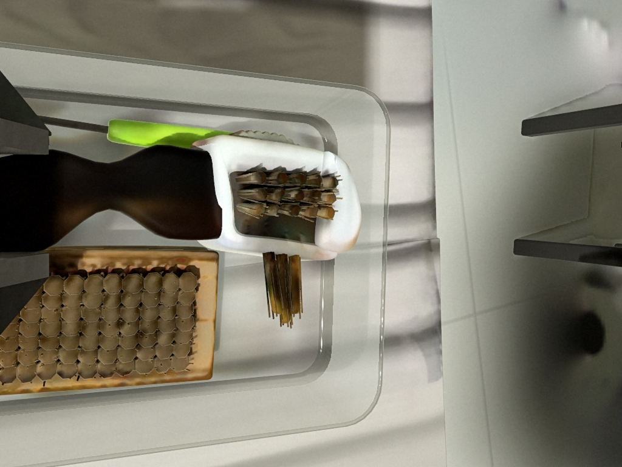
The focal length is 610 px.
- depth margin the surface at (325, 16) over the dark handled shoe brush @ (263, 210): 74 millimeters.
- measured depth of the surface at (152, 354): 198 millimeters.
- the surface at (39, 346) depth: 187 millimeters.
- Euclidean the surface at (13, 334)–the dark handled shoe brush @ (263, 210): 83 millimeters.
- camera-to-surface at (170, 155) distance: 178 millimeters.
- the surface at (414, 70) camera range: 275 millimeters.
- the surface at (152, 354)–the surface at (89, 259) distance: 36 millimeters.
